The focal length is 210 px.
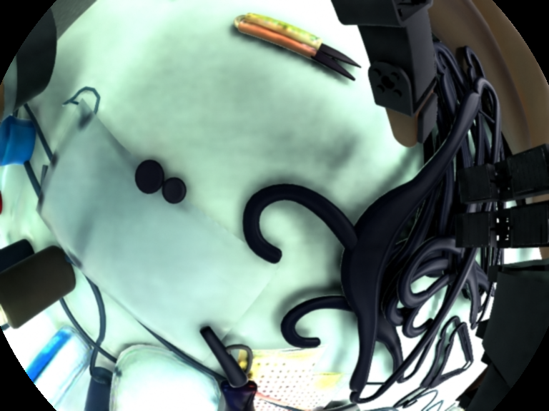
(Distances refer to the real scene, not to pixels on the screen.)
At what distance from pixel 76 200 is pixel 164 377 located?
0.163 meters

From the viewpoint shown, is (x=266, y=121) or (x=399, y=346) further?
(x=399, y=346)

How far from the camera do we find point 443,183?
12.6 centimetres

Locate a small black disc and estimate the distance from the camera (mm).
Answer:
[176,191], 122 mm

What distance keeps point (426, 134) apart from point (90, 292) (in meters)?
0.288

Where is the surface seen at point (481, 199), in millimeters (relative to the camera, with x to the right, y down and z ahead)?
(130, -4, 83)

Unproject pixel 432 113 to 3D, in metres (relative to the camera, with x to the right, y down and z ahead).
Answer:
(0.078, -0.046, 0.074)

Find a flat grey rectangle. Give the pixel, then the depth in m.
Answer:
(90, 220), 0.110 m

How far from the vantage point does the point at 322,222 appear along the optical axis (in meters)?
0.141

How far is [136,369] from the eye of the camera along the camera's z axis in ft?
0.364

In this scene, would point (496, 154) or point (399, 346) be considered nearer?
point (496, 154)

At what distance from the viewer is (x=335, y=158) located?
13.5 centimetres

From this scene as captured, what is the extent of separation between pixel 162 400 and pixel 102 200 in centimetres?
16.7

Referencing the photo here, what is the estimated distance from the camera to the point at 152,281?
4.97 inches

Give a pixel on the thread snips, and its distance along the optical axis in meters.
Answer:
(288, 38), 0.109 meters

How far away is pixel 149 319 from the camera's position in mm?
130

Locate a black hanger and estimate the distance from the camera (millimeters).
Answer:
[376,242], 121 millimeters

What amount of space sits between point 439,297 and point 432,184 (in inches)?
6.43

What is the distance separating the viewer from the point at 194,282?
132 millimetres

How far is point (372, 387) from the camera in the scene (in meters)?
0.190
